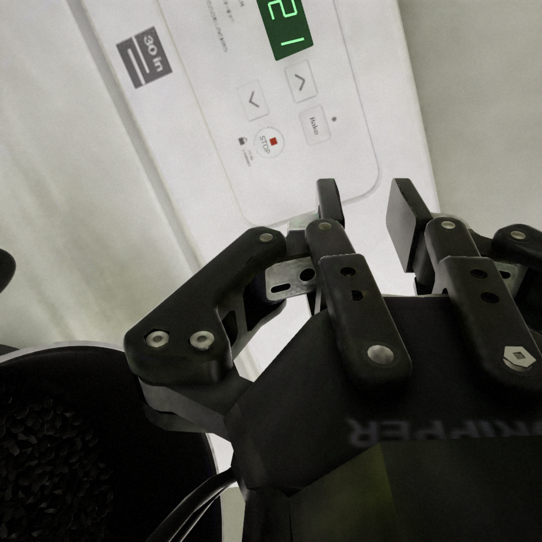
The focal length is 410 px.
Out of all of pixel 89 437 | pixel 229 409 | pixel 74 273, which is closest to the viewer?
pixel 229 409

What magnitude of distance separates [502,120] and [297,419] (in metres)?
0.324

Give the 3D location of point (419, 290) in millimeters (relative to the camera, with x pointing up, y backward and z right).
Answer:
(-7, -134, 49)

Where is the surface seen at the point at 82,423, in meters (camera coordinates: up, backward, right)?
(-0.111, -0.297, -0.137)

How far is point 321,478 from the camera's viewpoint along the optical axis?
5.1 centimetres

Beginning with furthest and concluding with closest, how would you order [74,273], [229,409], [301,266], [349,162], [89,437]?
[74,273], [89,437], [349,162], [301,266], [229,409]

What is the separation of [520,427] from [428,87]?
30.8 cm

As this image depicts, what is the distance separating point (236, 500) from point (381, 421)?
0.482 m

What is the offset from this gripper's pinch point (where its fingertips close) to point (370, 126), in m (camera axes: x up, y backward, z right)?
(0.055, -0.070, 0.021)

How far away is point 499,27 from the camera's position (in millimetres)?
286

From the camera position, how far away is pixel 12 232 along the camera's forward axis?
299 millimetres

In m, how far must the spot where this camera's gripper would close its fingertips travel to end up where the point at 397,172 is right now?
0.093

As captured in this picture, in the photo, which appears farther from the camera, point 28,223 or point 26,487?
point 28,223

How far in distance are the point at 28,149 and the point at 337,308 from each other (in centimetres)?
30.3

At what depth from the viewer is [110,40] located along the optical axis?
0.232 m

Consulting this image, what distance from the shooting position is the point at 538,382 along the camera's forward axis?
0.238 feet

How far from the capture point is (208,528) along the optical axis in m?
0.274

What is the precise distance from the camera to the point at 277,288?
0.416 ft

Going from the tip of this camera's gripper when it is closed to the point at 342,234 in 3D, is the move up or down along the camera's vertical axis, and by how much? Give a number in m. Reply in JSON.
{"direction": "down", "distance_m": 0.019}

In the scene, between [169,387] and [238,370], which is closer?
[169,387]

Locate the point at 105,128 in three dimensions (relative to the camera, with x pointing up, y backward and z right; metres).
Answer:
(0.098, -0.283, -0.115)

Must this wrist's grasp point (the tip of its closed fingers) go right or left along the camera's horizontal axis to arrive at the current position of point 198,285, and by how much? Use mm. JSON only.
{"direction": "left", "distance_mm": 56}

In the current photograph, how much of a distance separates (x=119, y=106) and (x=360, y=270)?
0.812ft

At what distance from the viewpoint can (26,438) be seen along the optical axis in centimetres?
26.0

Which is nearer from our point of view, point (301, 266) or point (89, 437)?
point (301, 266)

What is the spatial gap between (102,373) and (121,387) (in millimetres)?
19

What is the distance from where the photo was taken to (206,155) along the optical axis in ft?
0.830
